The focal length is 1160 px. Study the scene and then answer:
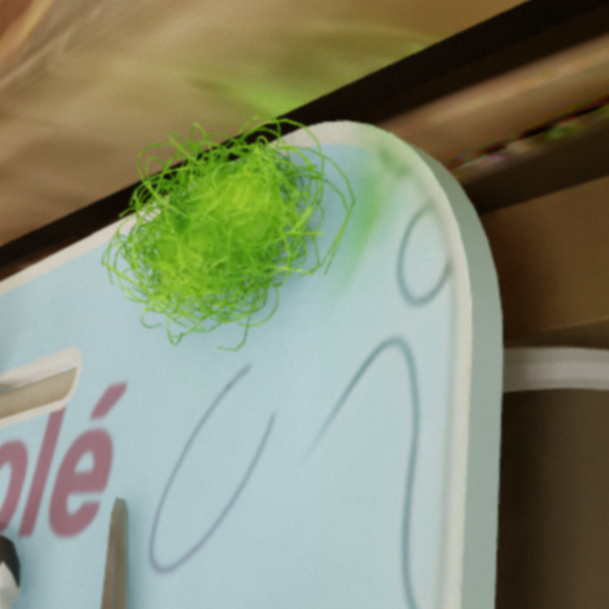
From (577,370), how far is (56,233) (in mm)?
258

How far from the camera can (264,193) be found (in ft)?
0.882

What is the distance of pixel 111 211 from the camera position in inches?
19.28

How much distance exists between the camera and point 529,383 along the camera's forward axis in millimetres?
362

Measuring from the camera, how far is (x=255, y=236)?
0.879 feet

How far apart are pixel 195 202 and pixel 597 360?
157 mm

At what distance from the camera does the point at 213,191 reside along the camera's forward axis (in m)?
0.270

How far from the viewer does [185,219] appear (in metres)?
0.280

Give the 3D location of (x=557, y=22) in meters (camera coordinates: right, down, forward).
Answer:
(0.069, -0.077, 0.311)

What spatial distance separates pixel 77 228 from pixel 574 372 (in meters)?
0.244

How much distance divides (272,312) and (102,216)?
0.238m

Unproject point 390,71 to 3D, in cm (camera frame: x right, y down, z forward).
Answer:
(2.6, -7.0, 34.8)

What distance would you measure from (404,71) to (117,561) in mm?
164

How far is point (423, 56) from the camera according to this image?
33.7 cm

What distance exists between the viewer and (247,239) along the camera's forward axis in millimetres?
268

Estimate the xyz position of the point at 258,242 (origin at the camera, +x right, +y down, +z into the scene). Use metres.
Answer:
(-0.011, -0.014, 0.268)

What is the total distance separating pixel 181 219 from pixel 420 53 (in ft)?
0.318

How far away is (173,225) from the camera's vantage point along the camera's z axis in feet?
0.927
